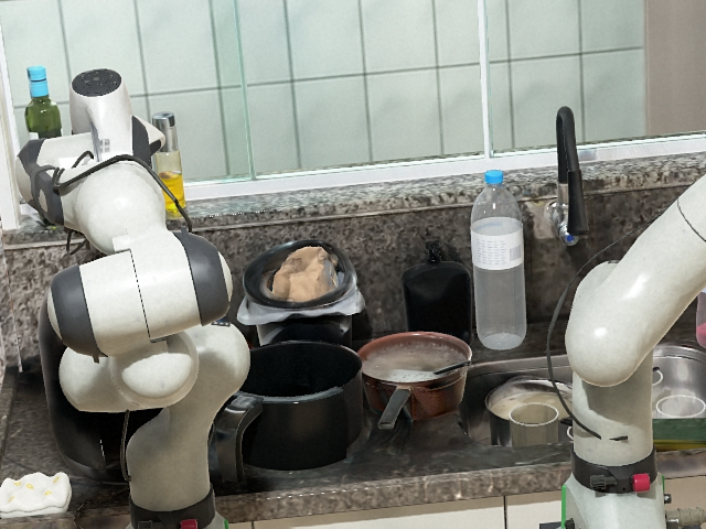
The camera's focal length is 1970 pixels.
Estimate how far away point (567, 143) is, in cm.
321.1
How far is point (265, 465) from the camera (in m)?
3.091
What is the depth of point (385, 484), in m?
2.993
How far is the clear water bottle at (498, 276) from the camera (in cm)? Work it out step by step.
Real size ≈ 29.9 cm
Endpoints: (495, 183), (501, 349)
Size in the image = sqrt((501 - 495)^2 + (349 - 183)^2) = 166 px
Distance = focal length * real size / size in the image = 1970 * 29.9 / 166 = 354.8 cm
